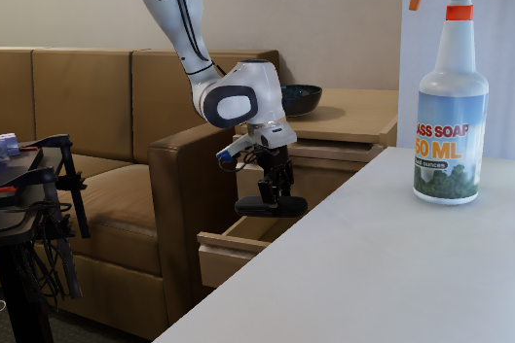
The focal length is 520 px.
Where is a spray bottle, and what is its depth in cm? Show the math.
Position in the image: (438, 108)
Edge pixels: (445, 203), (459, 20)
Span in the image = sqrt((459 - 445)^2 + (203 - 20)^2) = 184 px
Actual span ≈ 22.9 cm
Distance from the camera = focal length * actual span / span in the image = 520 * 22.9 / 184 = 64.7 cm
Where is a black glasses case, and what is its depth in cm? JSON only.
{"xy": [249, 207], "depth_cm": 122.4}
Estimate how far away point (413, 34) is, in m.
0.859
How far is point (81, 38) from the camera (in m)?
2.331
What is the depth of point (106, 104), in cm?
211.0
